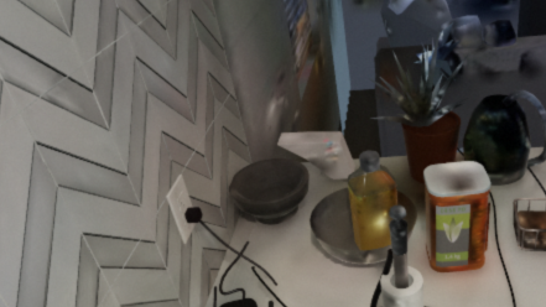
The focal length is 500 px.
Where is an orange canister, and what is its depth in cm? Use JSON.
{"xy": [447, 203], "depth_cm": 100.3}
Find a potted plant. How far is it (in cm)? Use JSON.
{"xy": [431, 145], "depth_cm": 130.5}
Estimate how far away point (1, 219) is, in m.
0.56
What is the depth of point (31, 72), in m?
0.62
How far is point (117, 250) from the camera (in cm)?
78.2
